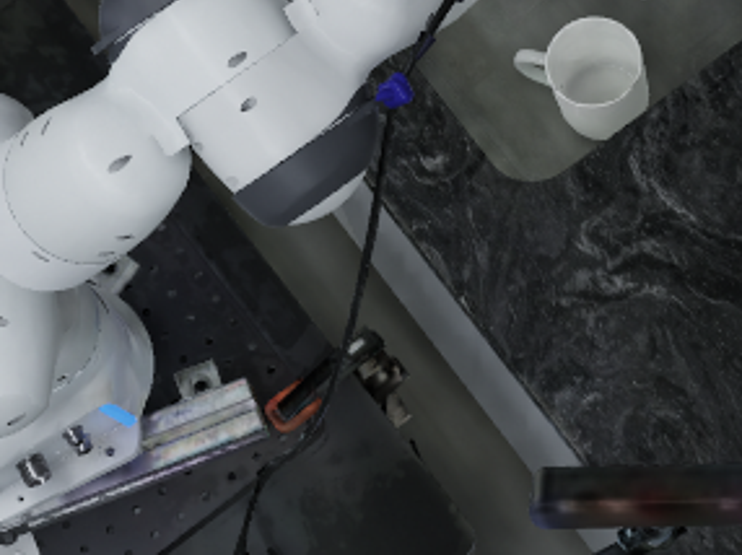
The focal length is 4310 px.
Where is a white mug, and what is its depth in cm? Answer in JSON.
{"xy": [590, 86], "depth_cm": 357.9}
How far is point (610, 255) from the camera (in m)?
3.39
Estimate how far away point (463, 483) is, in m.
4.24
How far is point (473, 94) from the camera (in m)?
3.59
